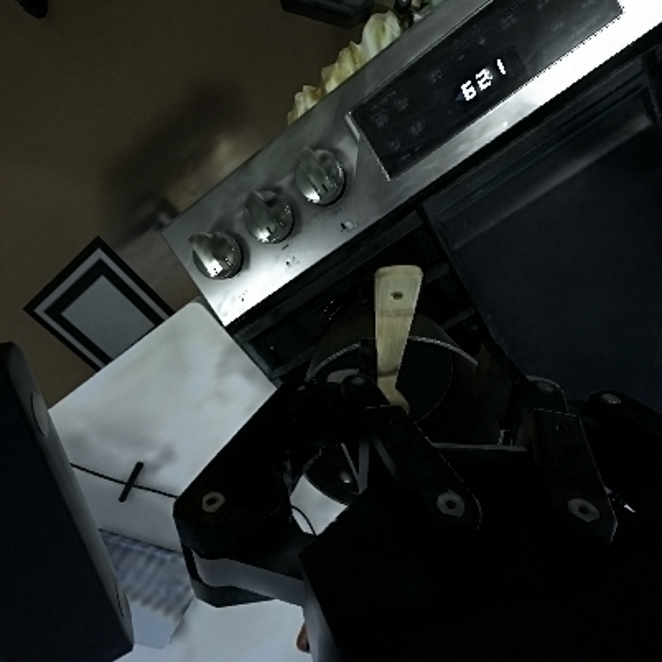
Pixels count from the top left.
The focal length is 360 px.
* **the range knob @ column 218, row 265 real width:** 5.2cm
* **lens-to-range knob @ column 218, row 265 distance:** 37.5cm
